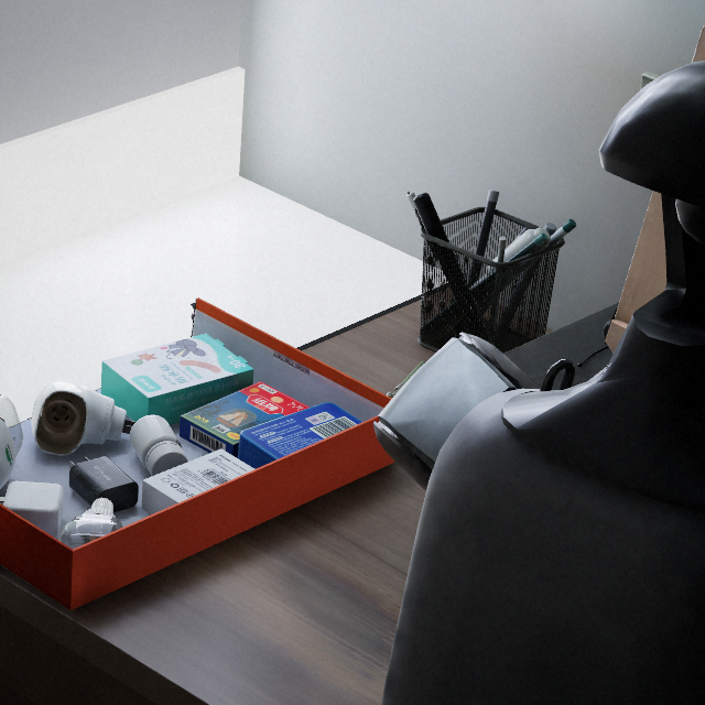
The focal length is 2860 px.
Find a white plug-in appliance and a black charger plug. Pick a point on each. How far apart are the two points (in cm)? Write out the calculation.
White plug-in appliance: pixel (58, 426), depth ~ 207.0 cm
Black charger plug: pixel (93, 478), depth ~ 199.6 cm
Offset in the image plane ~ 4.6 cm
Depth offset = 207.0 - 199.6 = 7.4 cm
Total distance = sqrt(offset in the image plane**2 + depth offset**2) = sqrt(4.6**2 + 7.4**2) = 8.7 cm
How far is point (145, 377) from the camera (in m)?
2.11
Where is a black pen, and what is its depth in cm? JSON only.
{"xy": [422, 208], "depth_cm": 220.7}
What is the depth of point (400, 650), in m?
1.46
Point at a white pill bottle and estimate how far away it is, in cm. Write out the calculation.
Pixel: (156, 425)
Opposite edges: (135, 450), (170, 426)
Size in the image = sqrt((170 - 135)**2 + (450 - 426)**2) = 42 px
True size ~ 3.1 cm
Depth = focal length * true size / size in the image = 2860 * 3.1 / 42 = 211.1 cm
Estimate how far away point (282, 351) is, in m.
2.14
